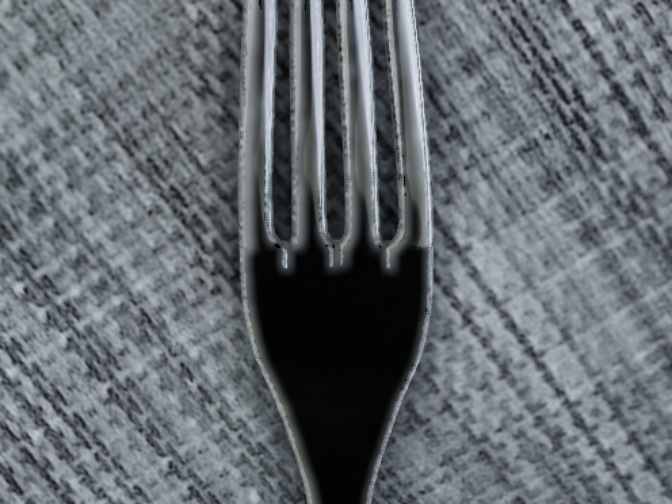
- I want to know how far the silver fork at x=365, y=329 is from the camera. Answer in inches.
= 4.9
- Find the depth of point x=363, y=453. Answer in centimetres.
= 12.5
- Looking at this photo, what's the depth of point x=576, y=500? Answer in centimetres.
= 13.4
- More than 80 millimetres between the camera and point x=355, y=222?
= Yes
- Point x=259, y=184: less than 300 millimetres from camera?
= Yes
